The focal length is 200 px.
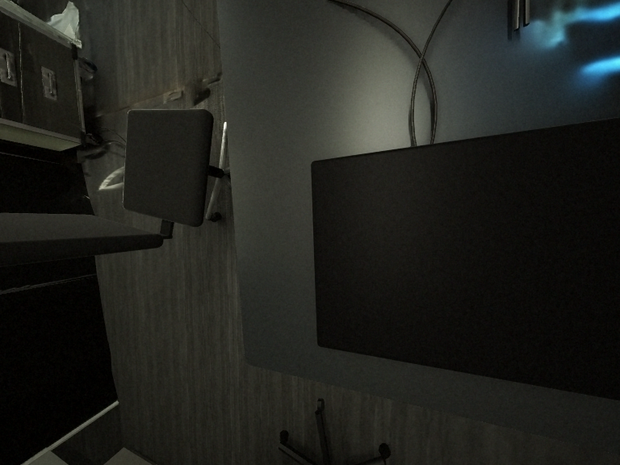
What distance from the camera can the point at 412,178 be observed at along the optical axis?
0.788 ft

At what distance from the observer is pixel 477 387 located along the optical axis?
0.280m

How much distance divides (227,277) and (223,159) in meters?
0.747

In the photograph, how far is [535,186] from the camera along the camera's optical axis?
0.204 metres

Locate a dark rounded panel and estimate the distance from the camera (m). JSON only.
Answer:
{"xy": [163, 182], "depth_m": 0.821}

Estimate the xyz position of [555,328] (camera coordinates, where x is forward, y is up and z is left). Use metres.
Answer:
(0.205, -0.097, -0.248)

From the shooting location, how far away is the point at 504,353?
0.723 ft

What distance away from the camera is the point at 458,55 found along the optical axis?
0.266 m

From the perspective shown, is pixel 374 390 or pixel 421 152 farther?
pixel 374 390

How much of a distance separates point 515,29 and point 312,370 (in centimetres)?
55.0

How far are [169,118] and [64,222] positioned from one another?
49.7 cm

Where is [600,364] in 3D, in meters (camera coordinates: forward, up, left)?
(0.195, -0.128, -0.281)

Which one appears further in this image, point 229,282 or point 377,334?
point 229,282

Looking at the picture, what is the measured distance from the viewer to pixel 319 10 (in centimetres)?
32.3

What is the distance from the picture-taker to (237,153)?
1.280 feet

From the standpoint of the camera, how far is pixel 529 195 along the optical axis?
8.10 inches

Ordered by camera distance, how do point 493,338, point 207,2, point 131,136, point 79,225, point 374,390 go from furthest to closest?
point 207,2, point 131,136, point 79,225, point 374,390, point 493,338

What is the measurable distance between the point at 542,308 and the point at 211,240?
4.884ft
